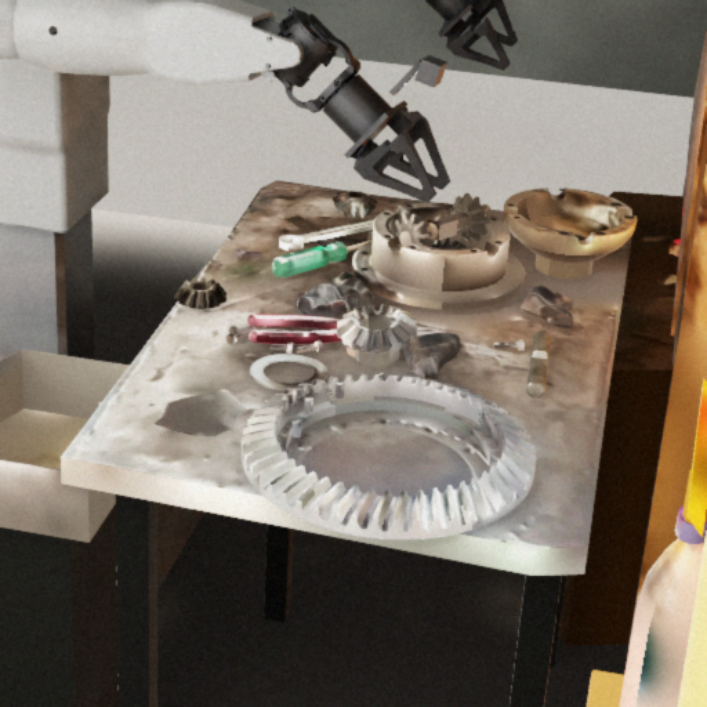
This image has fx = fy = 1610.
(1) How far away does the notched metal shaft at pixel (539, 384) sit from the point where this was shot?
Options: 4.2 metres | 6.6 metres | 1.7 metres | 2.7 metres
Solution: 1.7 metres
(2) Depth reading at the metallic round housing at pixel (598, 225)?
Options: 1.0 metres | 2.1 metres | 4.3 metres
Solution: 2.1 metres
